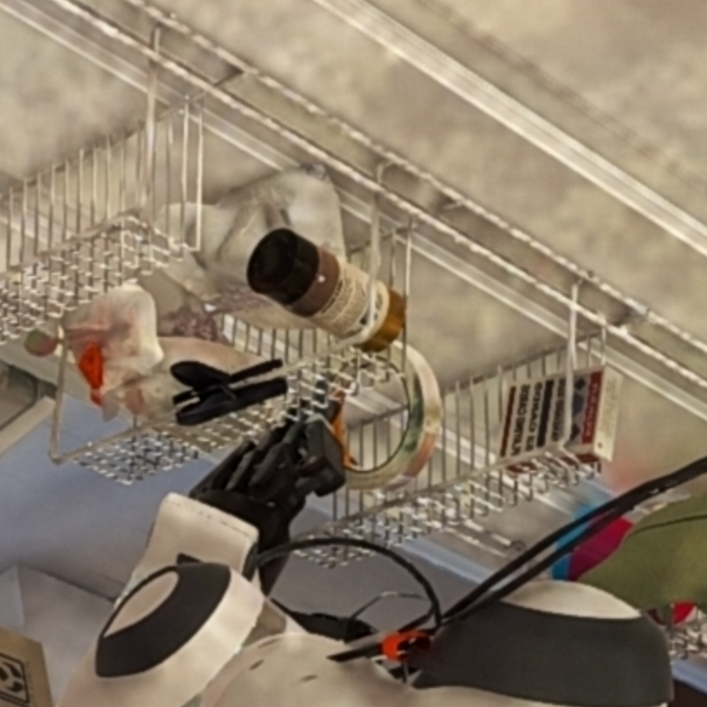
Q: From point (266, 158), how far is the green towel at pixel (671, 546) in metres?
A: 0.47 metres.
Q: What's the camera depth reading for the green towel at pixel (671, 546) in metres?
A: 1.87 metres.
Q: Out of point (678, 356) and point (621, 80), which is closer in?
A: Point (621, 80).
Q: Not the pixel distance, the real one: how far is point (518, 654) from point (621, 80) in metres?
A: 0.48 metres.
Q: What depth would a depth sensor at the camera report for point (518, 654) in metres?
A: 1.15 metres.
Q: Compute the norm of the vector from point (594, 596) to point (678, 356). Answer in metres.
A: 0.66 metres.
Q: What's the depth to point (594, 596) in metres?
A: 1.18 metres.
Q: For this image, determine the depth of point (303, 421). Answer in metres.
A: 1.75 metres.
